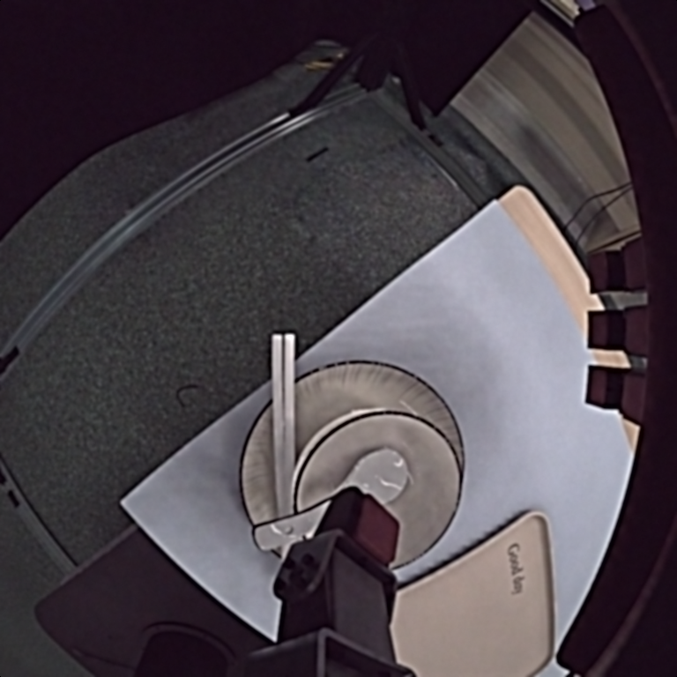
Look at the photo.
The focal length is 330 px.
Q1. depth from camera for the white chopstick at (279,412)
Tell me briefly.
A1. 0.219 m or so.

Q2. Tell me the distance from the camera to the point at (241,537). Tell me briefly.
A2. Estimated at 0.239 m.

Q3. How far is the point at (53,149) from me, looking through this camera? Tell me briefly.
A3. Around 0.669 m.

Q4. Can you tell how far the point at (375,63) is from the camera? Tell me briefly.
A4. About 0.903 m.

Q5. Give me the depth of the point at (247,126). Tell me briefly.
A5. 0.957 m from the camera.

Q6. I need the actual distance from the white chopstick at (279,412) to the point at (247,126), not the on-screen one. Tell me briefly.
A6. Around 1.117 m, point to point.

